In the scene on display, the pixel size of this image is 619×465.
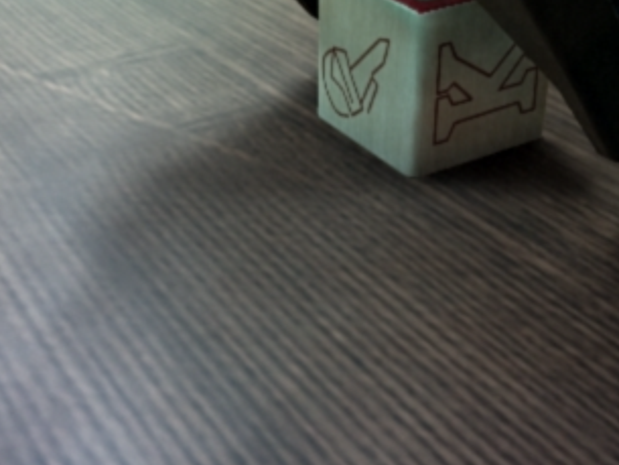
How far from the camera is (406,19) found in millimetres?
179

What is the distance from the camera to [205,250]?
6.86 inches

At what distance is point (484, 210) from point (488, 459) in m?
0.058

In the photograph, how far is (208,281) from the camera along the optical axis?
16.7 cm

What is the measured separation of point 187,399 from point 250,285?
0.087ft

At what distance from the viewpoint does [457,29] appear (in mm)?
182

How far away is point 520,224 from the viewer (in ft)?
0.594

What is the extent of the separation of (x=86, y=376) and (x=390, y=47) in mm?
75

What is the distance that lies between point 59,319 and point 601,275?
79 mm

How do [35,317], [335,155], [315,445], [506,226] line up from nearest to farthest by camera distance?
1. [315,445]
2. [35,317]
3. [506,226]
4. [335,155]

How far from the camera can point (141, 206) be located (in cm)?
18.6

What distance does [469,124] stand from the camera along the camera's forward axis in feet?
0.633

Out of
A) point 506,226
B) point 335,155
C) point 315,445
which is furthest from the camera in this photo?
point 335,155

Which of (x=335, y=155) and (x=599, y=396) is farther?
(x=335, y=155)

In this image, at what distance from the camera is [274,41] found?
0.245 meters

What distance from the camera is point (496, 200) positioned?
0.187 metres

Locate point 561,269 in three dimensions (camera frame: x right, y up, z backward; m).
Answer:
(0.037, -0.005, -0.170)

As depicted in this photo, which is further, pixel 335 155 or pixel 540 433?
pixel 335 155

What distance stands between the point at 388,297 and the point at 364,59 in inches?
1.90

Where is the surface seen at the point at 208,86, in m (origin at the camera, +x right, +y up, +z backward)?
(-0.020, 0.029, -0.225)

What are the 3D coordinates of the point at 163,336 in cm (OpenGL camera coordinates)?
(-2.0, -1.4, -15.6)

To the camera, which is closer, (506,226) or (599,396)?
(599,396)

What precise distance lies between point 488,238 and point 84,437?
0.072 meters
